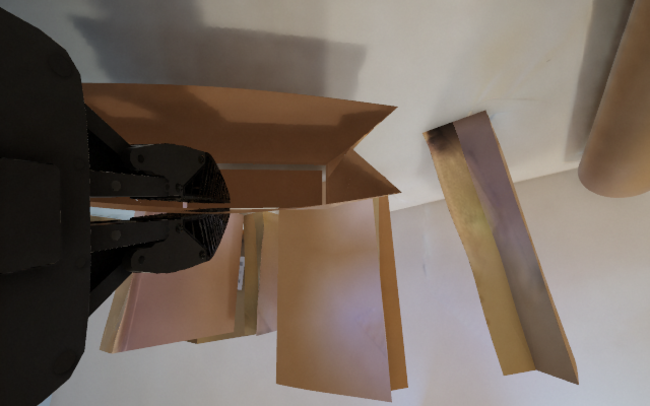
Query: In terms of distance to the camera, which is greater: the standing brown paper bag near [484, 217] or the surface at [349, 215]?
Result: surface at [349, 215]
Query: In terms of distance to the camera, which is greater: the surface at [241, 217] or the surface at [467, 217]?
Result: surface at [241, 217]
Query: In terms of distance to the camera, which is greater: the surface at [203, 245] or the surface at [36, 365]?
Result: surface at [203, 245]
Query: In terms of distance to the camera, which is greater: the surface at [234, 242] or the surface at [336, 376]?
Result: surface at [234, 242]
